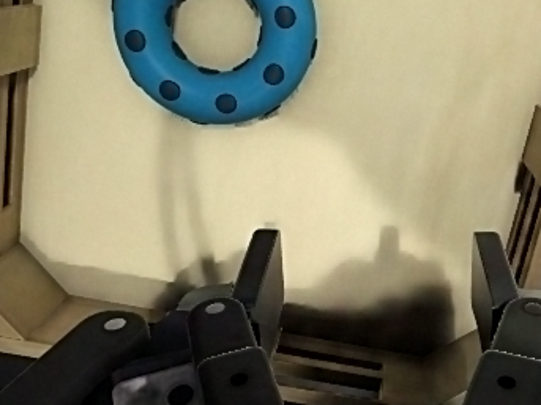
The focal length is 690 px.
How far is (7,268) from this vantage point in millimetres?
390

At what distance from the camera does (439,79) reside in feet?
1.133

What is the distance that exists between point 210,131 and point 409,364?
0.170 m

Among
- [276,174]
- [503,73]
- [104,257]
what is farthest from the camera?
[104,257]

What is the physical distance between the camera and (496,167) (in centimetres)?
35.6

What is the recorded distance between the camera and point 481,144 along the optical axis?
0.353m

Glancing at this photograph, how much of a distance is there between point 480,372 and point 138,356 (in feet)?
0.219

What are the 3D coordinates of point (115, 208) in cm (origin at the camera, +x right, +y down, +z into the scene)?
(-8.2, 0.3, 39.6)

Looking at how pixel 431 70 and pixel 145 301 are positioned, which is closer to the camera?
pixel 431 70

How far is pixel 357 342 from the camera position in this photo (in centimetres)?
40.2

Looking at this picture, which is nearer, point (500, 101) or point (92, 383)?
point (92, 383)

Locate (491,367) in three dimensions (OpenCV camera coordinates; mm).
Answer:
(37, 28, 114)

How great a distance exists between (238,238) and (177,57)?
0.105 m

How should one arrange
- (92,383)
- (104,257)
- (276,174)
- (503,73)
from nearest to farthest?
(92,383) < (503,73) < (276,174) < (104,257)

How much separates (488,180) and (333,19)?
117mm

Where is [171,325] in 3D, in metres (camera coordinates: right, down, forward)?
(-0.020, 0.026, 0.151)

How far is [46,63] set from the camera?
0.375 metres

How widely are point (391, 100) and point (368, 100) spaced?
0.012 m

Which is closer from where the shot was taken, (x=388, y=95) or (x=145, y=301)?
(x=388, y=95)

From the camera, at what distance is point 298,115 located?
0.363 metres

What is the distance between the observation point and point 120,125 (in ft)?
1.246

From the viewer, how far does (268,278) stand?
0.551 feet

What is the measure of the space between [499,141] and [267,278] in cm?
22.6
